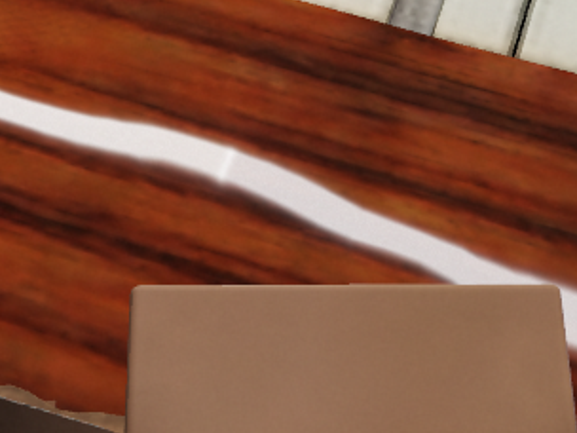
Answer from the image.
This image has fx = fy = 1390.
How long would a straight line from the point at (323, 42) to the point at (219, 156) be (cm)? Roughly is fine. Return JSON.
Answer: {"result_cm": 3}
How long would a straight line from the point at (500, 293) to the point at (314, 18) be (cm)? Roughly is fine. Return JSON.
Answer: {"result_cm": 17}
How long would a straight line from the point at (479, 141) to the point at (295, 25) be (cm)? Roughly is fine. Return JSON.
Answer: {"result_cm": 4}
I'm trying to figure out if the point at (500, 293) or the point at (314, 18) is closer to the camera. Which? Return JSON.
Answer: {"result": "point at (500, 293)"}
